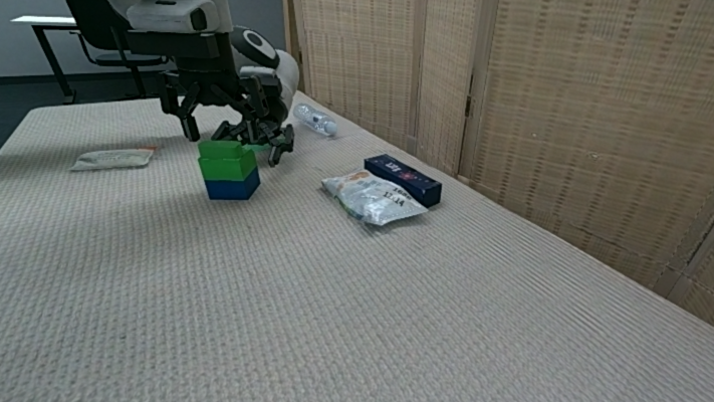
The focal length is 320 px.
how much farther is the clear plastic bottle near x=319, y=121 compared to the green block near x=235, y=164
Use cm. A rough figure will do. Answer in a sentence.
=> That's about 28 centimeters.
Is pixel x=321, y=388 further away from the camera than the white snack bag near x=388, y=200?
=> No.
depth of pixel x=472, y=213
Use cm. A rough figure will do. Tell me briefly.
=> Around 52 centimeters.
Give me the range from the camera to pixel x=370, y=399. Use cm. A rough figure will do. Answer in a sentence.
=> It's about 28 centimeters away.
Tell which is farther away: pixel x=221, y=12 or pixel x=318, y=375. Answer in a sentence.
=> That would be pixel x=221, y=12.
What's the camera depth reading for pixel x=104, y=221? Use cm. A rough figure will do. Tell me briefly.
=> 55 centimeters.
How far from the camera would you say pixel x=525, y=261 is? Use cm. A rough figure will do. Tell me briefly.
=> Close to 41 centimeters.
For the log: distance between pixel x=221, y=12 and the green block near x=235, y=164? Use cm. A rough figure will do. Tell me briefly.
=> ~21 centimeters
